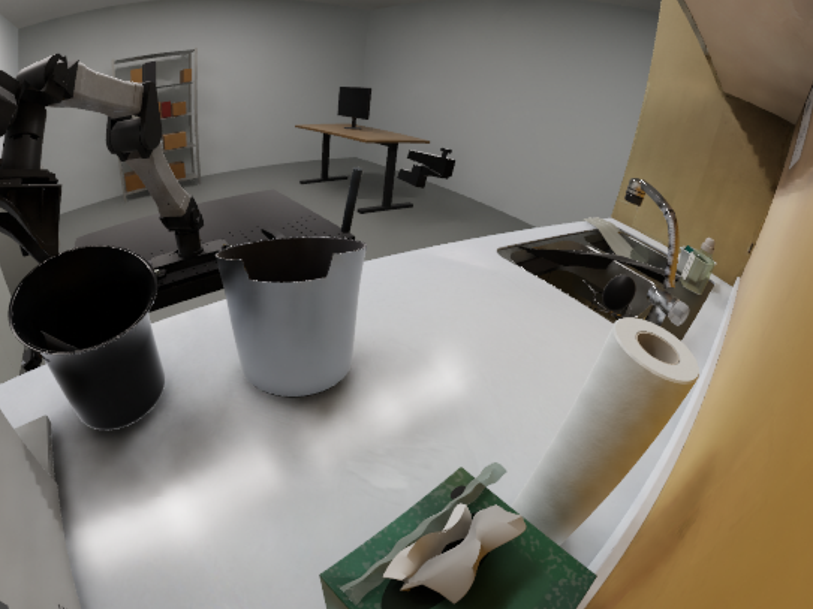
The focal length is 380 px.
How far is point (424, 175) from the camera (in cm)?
96.5
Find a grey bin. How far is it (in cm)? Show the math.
Pixel: (306, 343)
Endpoints: (229, 317), (356, 317)
Apparent size = 356 - 229 = 127 px
Real size ≈ 13.8 cm
Depth = focal length · real size / apparent size = 380 · 13.8 / 127 = 41.3 cm
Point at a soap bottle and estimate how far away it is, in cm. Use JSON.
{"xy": [698, 276], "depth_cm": 88.1}
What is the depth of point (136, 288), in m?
0.370
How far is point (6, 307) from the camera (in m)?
1.293
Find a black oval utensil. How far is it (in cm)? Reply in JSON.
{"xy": [625, 295], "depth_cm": 72.8}
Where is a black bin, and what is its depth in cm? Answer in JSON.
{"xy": [126, 362], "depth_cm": 32.4}
